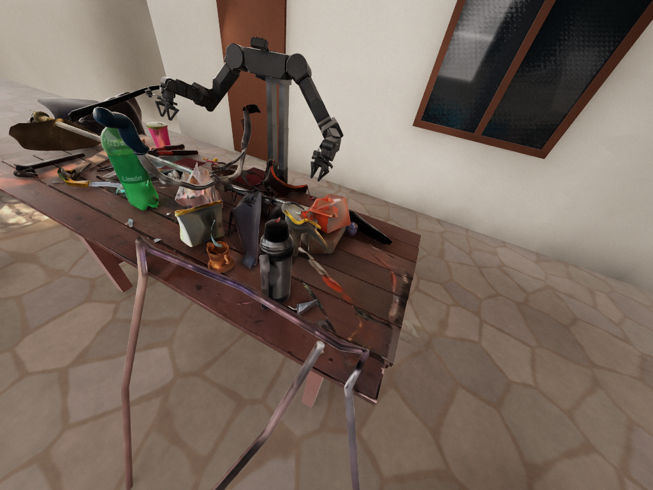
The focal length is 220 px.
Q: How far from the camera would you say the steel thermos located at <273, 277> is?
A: It's roughly 23.6 in from the lens.
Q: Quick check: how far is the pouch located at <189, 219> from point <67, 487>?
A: Around 44.3 in, point to point.
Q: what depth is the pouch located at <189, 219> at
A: 29.1 in from the camera.
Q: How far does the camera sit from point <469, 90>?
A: About 79.5 in.
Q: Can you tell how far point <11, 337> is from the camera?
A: Somewhere near 47.4 in.
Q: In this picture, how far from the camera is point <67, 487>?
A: Close to 33.0 in.
